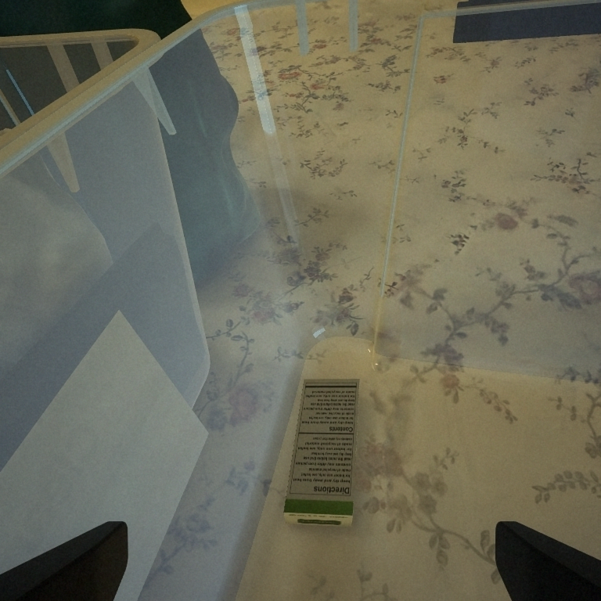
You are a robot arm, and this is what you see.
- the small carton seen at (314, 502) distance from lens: 11 inches
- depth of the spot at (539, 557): 3 inches
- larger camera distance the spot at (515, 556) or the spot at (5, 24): the spot at (5, 24)
